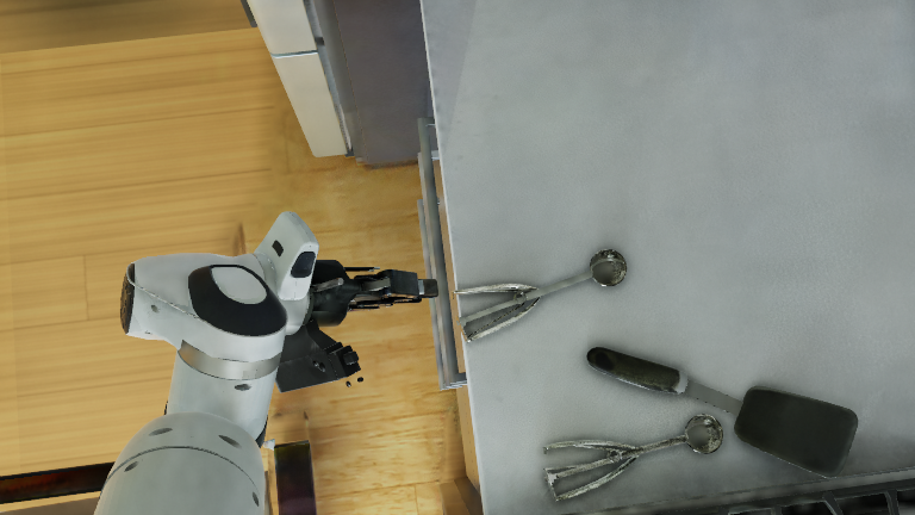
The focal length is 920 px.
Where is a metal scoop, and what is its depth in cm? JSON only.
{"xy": [698, 435], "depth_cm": 102.6}
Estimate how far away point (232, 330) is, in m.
0.814
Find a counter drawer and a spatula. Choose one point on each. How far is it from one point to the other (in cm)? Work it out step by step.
Counter drawer: at (448, 333), depth ≈ 110.6 cm
Spatula: at (803, 442), depth ≈ 98.8 cm
Difference across the image ≈ 39.9 cm
Depth difference = 110.6 − 98.8 = 11.8 cm
Total distance = √(difference across the image² + depth difference²) = √(39.9² + 11.8²) = 41.6 cm
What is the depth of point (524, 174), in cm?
106.9
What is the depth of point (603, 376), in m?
1.034
